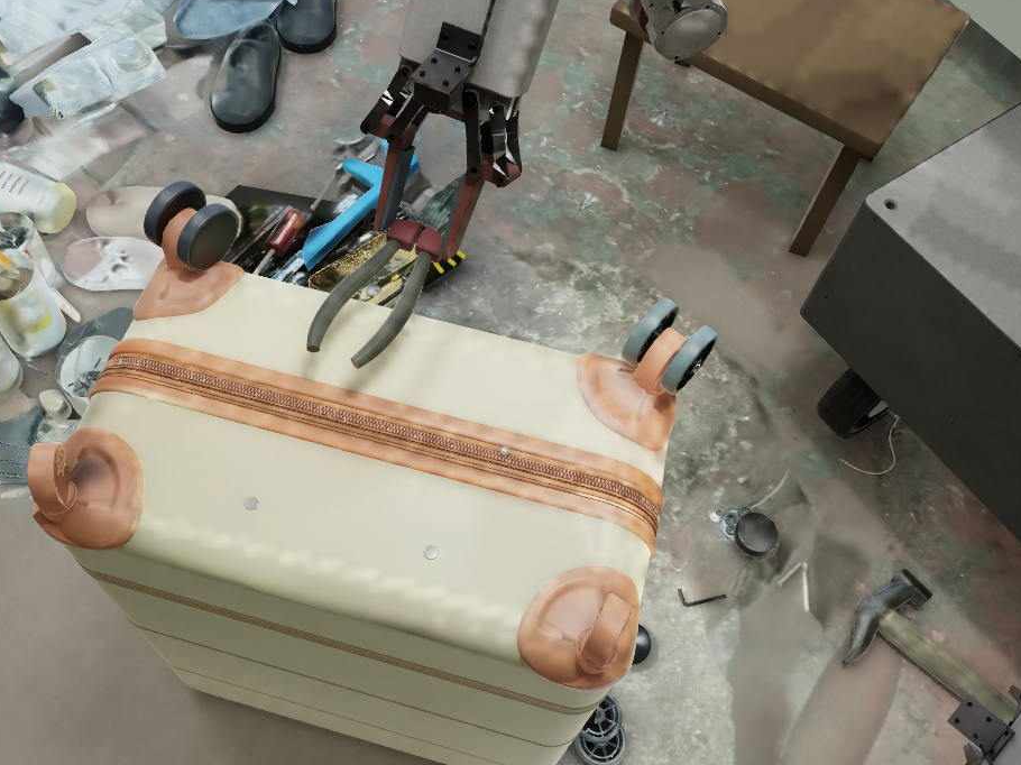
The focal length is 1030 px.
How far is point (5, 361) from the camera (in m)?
1.204
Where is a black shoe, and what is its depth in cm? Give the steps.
Pixel: (312, 16)
Edge pixels: (281, 4), (337, 4)
Apparent size = 337 - 281 = 56 px
Actual size ≈ 8.8 cm
Distance from the camera = focal length · actual size / apparent size = 1030 · 8.8 / 56 = 161.9 cm
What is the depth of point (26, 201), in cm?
131.4
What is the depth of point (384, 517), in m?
0.649
